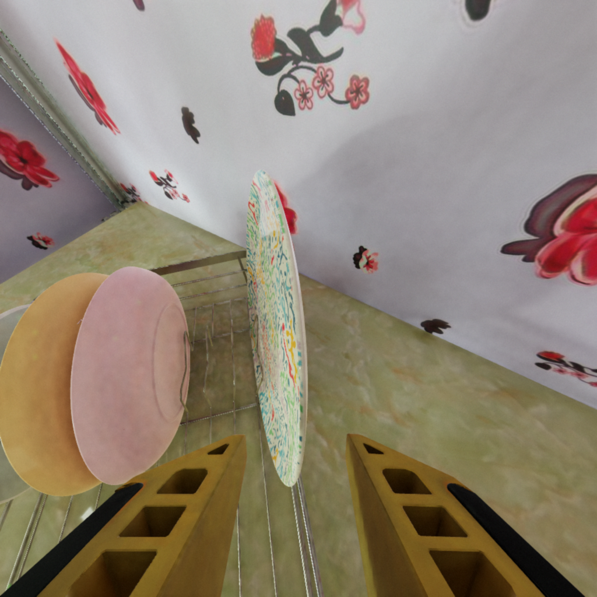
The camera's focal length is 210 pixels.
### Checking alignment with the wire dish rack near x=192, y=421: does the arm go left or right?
left

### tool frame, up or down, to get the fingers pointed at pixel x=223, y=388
down

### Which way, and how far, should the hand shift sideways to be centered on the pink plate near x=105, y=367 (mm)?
left 122 mm

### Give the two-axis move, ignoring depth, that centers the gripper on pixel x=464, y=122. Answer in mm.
right 122 mm, up 165 mm

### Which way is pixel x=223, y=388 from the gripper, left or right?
left

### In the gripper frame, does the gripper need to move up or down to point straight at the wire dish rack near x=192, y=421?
down

